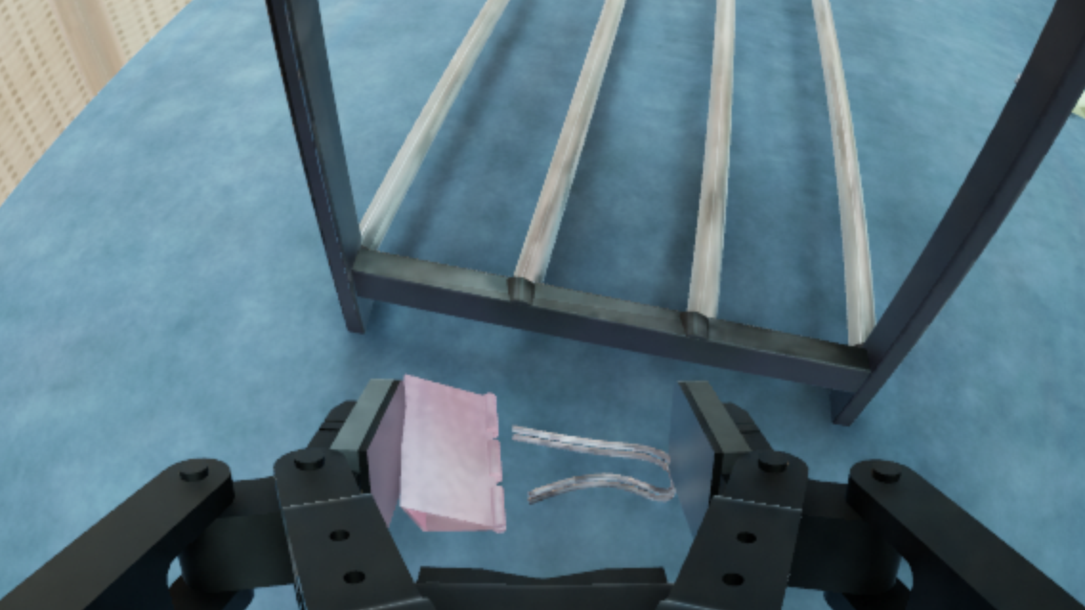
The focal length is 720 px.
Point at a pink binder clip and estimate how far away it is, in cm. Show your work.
Position in the image: (451, 492)
Edge pixels: (453, 388), (453, 531)
Size in the image = 531 - 388 = 143 px
Actual size ~ 3.2 cm
Depth = focal length * actual size / size in the image = 720 * 3.2 / 143 = 16.1 cm
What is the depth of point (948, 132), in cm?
33.9
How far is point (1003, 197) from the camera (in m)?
0.145
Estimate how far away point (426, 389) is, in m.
0.160
